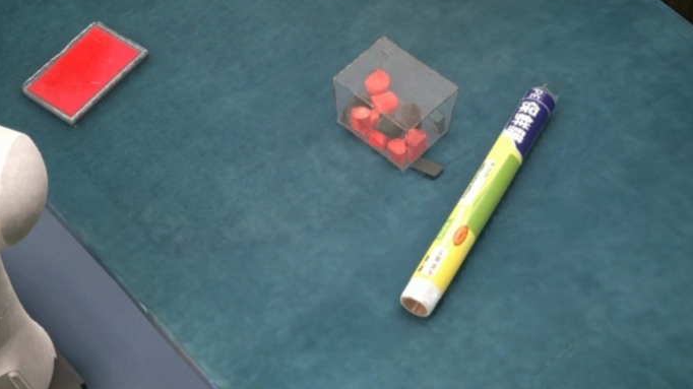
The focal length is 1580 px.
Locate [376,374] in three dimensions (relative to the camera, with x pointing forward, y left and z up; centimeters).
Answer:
(157.7, -3.0, -17.9)

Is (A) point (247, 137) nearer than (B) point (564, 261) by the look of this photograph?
No

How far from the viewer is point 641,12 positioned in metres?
1.838

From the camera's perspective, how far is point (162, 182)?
1.727 metres

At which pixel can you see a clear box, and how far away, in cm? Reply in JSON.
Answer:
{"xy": [390, 123], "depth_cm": 167.2}

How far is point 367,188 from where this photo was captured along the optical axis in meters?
1.710

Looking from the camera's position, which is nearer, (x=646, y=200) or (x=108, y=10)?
(x=646, y=200)

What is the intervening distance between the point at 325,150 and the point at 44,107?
1.076 feet

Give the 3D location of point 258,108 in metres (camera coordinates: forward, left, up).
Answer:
(1.781, 0.099, 0.097)

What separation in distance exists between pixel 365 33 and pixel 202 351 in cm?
45.4

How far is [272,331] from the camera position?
63.42 inches

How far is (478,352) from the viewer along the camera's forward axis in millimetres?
1586

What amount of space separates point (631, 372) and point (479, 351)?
152 millimetres

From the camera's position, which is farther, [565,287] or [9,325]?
[565,287]

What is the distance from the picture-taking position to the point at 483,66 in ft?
5.912

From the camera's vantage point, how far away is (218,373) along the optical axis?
158.5cm

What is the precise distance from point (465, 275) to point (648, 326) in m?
0.193

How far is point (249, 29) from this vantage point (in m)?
1.850
